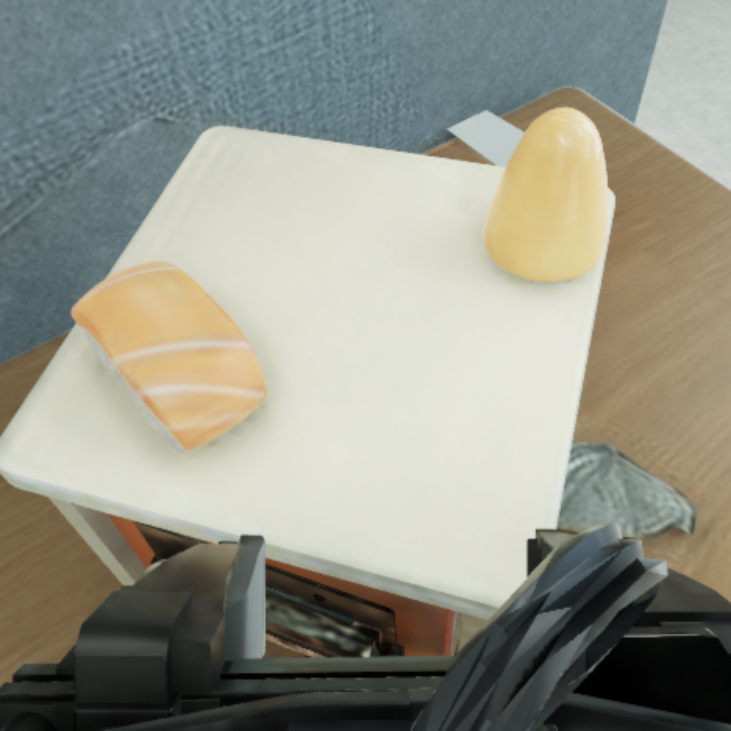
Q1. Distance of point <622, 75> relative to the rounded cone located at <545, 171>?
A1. 35.4 cm

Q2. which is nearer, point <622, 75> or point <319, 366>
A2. point <319, 366>

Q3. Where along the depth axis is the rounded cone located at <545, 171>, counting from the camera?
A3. 20.5 cm

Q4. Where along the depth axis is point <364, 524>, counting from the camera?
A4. 18.4 cm

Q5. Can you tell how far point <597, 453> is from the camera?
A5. 30.6 cm

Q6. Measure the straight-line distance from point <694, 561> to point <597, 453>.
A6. 5.3 cm

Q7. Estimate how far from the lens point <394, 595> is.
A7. 20.1 cm

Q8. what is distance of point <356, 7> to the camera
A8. 35.6 cm

